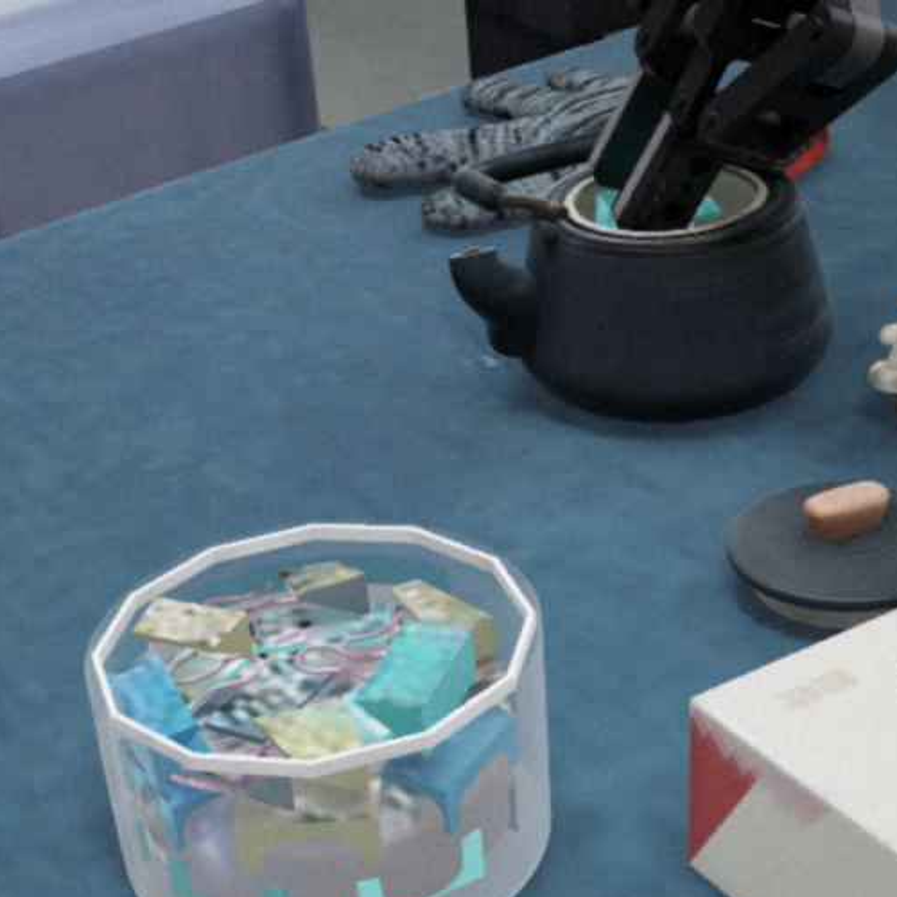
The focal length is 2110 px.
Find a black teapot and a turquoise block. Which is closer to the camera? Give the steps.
Black teapot: pixel (745, 300), depth ≈ 60.1 cm
Turquoise block: pixel (417, 686), depth ≈ 43.3 cm
Comparison: 43.3 < 60.1
Closer: turquoise block
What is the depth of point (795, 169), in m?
0.78
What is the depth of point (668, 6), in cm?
60.1
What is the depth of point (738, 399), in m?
0.61
